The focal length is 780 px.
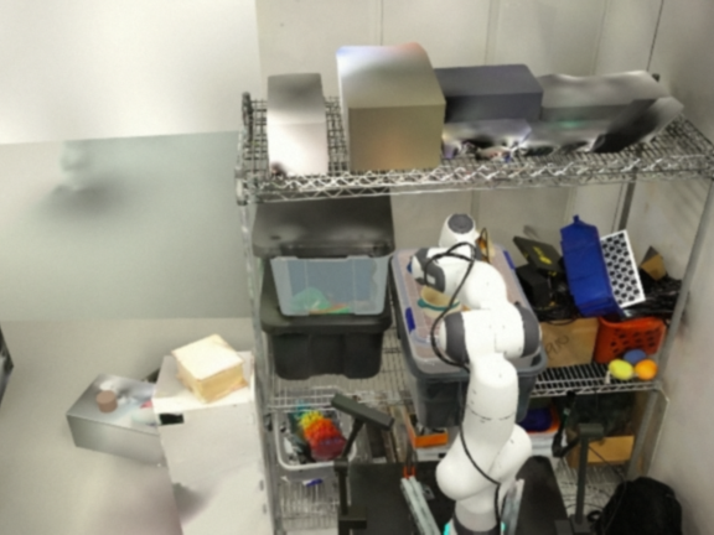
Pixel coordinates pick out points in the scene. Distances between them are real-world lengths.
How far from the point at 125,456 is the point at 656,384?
210.2 cm

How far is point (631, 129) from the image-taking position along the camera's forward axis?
6.899 feet

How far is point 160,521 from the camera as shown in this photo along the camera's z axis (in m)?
3.012

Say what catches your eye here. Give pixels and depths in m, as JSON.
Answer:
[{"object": "cream box", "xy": [205, 363], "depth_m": 2.434}, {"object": "flat black box", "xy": [534, 254], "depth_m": 2.800}, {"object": "blue bin", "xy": [596, 296], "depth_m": 2.526}]

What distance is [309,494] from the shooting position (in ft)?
10.227

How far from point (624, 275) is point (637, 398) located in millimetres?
606

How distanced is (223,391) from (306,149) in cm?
86.8

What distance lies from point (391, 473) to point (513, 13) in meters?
1.802

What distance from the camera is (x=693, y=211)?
2496mm

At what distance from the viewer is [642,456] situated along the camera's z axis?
2.976m

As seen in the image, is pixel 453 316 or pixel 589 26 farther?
pixel 589 26

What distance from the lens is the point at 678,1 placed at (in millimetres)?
2500

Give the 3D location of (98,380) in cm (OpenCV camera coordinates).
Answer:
(-111.3, 48.8, 336.0)

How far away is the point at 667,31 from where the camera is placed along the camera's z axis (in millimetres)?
2583

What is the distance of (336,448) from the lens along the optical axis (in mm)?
2928

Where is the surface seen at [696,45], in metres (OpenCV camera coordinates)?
(1.037, -0.681, 2.415)

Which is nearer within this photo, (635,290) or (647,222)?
(635,290)

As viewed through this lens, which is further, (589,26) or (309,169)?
(589,26)
